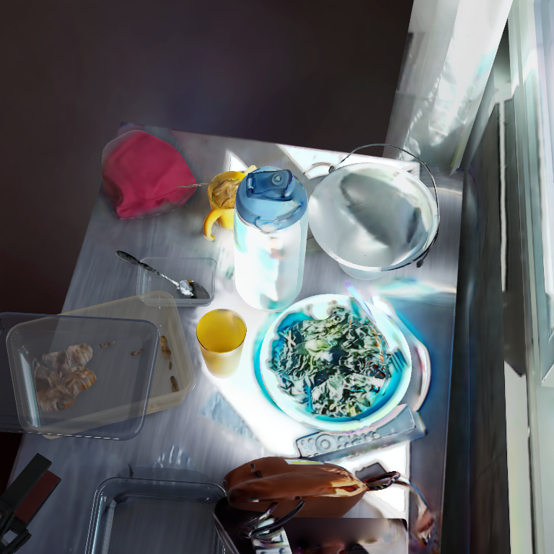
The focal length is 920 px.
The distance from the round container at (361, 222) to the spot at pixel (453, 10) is 0.4 metres.
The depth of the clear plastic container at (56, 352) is 1.3 metres.
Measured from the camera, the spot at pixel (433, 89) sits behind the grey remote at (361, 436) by 0.2 metres.
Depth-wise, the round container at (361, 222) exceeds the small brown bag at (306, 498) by 0.4 metres.
